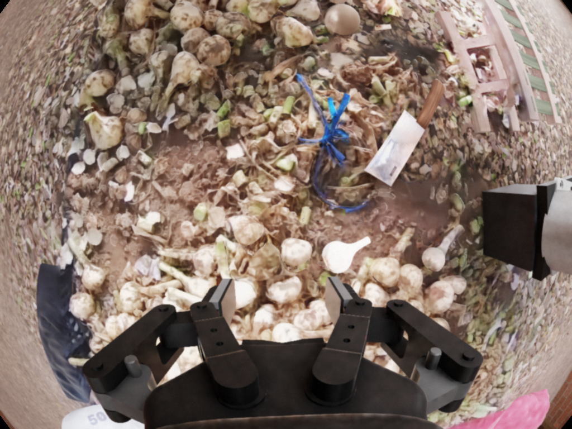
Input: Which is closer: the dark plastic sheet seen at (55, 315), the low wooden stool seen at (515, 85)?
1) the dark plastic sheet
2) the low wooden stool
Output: 2
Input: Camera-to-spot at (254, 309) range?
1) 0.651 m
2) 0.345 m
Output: 2
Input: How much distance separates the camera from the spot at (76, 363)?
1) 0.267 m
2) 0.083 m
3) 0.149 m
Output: 1
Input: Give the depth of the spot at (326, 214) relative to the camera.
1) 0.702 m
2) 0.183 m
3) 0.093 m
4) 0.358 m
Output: 4
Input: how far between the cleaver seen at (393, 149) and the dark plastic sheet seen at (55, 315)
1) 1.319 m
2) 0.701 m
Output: 2
